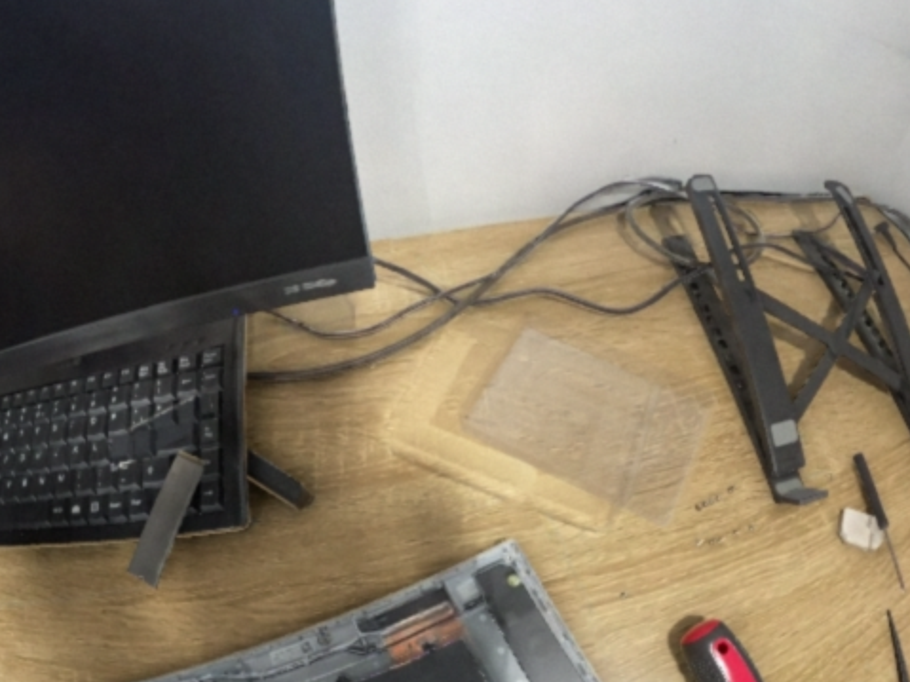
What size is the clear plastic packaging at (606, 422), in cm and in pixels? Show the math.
Physical span ≈ 14.6 cm
Edges: (484, 368), (698, 463)
Span in the image = √((698 − 484)² + (463 − 368)²) = 234 px
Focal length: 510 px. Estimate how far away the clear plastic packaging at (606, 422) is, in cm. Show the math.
Distance from the camera = focal length × physical span / span in the image = 510 × 14.6 / 234 = 31.8 cm
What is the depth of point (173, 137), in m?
0.159
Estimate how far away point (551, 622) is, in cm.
22.7
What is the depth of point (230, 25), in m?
0.141
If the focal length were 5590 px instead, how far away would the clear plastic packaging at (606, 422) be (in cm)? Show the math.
Distance from the camera = focal length × physical span / span in the image = 5590 × 14.6 / 234 = 348.8 cm
